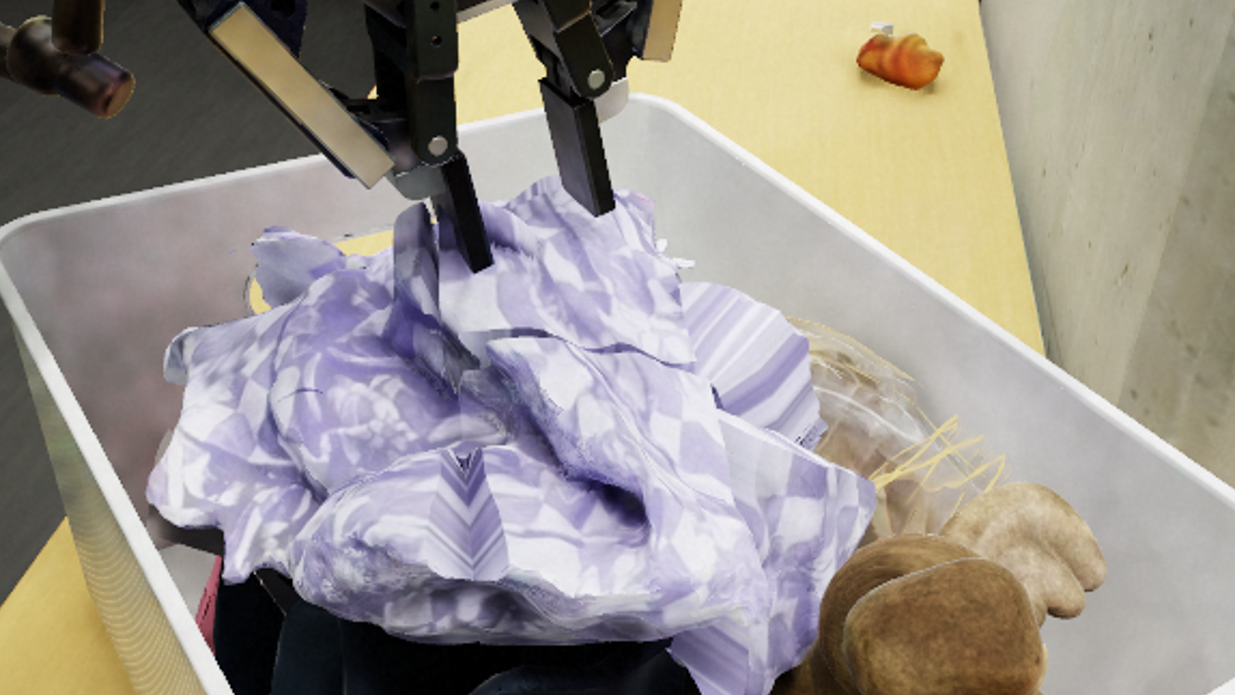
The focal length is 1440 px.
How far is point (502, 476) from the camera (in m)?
0.376
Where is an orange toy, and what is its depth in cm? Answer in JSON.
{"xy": [917, 57], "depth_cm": 108.2}
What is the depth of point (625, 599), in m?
0.353
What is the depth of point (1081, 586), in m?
0.402
